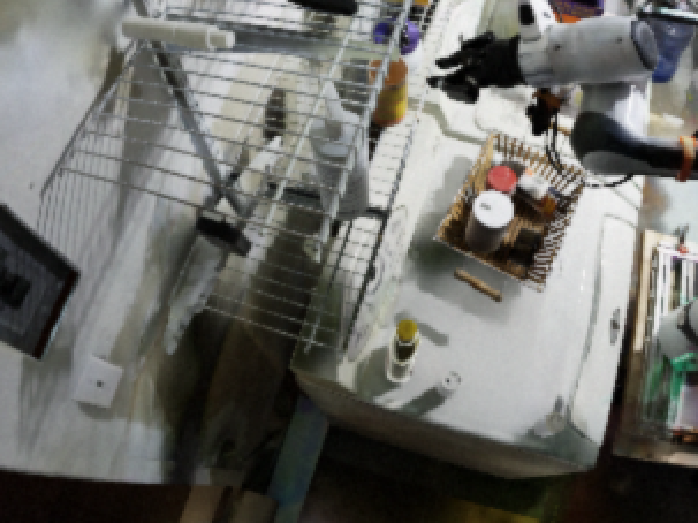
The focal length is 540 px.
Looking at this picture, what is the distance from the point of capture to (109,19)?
549 mm

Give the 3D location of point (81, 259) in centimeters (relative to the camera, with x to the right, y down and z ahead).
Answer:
(-33.7, 0.4, 62.9)

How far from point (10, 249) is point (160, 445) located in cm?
61.7

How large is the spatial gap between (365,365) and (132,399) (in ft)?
1.54

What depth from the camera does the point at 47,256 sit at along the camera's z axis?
0.60m

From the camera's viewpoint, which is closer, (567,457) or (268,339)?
(567,457)

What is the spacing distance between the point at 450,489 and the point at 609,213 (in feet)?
3.74

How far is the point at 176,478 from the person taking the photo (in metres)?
1.12

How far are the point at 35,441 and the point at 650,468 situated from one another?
6.653 ft

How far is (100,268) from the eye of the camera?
2.218 ft

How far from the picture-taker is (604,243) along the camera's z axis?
1.20 metres

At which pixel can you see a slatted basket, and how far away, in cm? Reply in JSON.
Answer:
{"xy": [524, 213], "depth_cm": 121.7}

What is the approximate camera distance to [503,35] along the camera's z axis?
1.45 m

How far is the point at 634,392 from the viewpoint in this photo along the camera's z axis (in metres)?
1.17

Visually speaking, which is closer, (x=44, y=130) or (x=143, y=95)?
(x=44, y=130)

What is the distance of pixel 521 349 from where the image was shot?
1103 mm

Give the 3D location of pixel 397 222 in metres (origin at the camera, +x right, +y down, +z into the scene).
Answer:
(0.103, -0.083, 1.148)

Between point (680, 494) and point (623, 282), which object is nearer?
point (623, 282)

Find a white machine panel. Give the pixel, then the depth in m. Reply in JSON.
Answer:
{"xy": [600, 362], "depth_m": 1.116}
